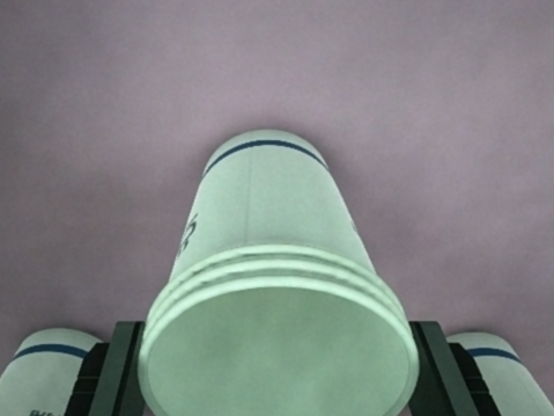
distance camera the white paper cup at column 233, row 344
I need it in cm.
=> 17.0
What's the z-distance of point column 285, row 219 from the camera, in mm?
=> 130
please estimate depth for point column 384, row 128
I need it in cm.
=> 19.4
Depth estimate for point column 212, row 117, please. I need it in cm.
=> 18.7
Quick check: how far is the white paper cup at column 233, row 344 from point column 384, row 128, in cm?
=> 10.1
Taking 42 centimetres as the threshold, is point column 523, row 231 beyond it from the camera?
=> no
